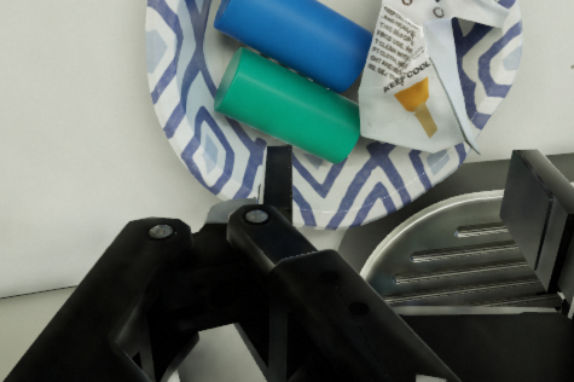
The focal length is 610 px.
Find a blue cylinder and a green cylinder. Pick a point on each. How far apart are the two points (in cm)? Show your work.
Blue cylinder: at (329, 58), depth: about 24.8 cm
Green cylinder: at (295, 122), depth: about 25.7 cm
Offset in the image plane: about 2.8 cm
Depth offset = 25.7 - 24.8 = 0.9 cm
Distance = sqrt(offset in the image plane^2 + depth offset^2) = sqrt(2.8^2 + 0.9^2) = 2.9 cm
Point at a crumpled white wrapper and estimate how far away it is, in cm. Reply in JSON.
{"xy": [416, 68], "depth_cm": 23.2}
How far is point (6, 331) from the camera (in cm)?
27.5
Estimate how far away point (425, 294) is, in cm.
29.7
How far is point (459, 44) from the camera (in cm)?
26.7
